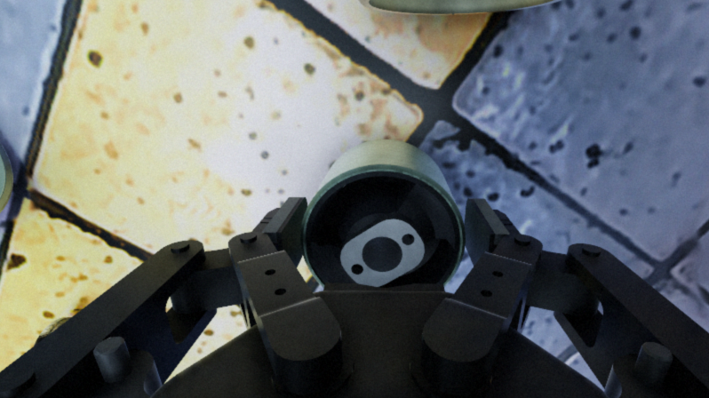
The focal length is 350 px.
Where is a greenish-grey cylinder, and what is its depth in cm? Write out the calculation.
Pixel: (402, 206)
Edge pixels: (304, 213), (460, 213)
Size in pixels = 460 - 304 = 156 px
True size: about 5.6 cm
Distance = focal length * true size / size in pixels = 350 * 5.6 / 156 = 12.6 cm
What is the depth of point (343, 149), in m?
0.170
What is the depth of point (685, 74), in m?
0.156
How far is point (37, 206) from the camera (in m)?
0.184
